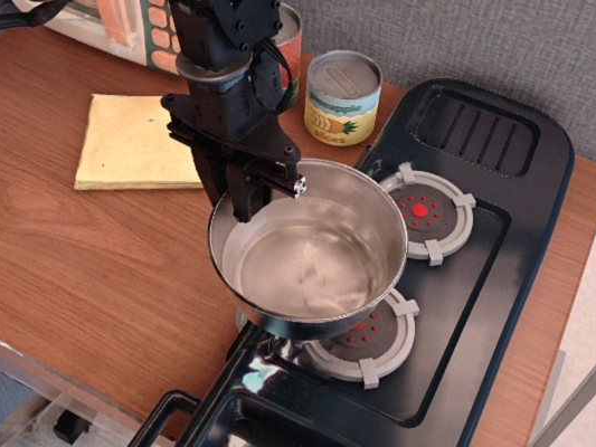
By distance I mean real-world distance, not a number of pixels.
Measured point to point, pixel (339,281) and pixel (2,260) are 27 cm apart.
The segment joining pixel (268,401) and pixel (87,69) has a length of 40 cm.
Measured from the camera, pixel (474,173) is 56 cm away.
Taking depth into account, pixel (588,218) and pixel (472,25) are 19 cm apart.
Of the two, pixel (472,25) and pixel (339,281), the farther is pixel (472,25).
